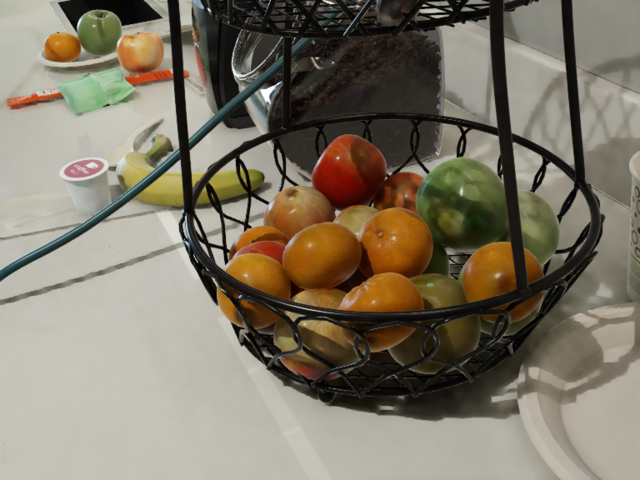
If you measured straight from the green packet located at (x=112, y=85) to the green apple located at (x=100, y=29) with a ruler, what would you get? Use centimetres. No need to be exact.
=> 16
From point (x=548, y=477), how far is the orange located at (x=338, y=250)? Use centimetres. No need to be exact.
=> 20
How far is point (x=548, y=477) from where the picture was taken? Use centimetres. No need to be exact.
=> 47
